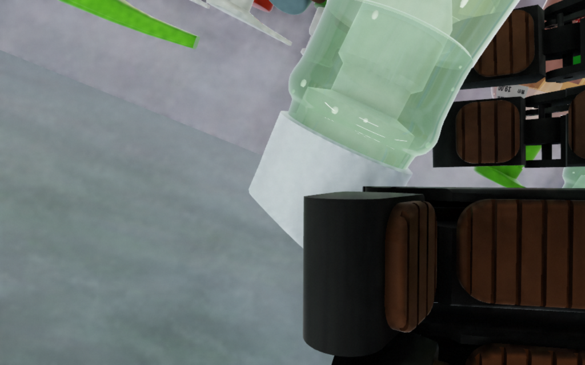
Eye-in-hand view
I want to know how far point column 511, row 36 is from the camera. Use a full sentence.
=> Seen from the camera, point column 511, row 36 lies at a depth of 4.0 inches.
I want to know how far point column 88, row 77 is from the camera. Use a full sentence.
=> Seen from the camera, point column 88, row 77 lies at a depth of 12.9 inches.
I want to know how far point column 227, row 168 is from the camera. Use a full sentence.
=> Seen from the camera, point column 227, row 168 lies at a depth of 10.5 inches.
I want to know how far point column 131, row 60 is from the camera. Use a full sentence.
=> Seen from the camera, point column 131, row 60 lies at a depth of 12.9 inches.
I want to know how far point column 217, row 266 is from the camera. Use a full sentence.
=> Seen from the camera, point column 217, row 266 lies at a depth of 5.6 inches.
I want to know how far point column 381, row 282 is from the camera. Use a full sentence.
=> Seen from the camera, point column 381, row 282 lies at a depth of 1.8 inches.
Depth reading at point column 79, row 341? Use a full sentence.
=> Point column 79, row 341 lies at roughly 3.4 inches from the camera.
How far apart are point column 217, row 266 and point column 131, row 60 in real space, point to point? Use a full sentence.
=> The vector from point column 217, row 266 to point column 131, row 60 has a length of 10.3 inches.
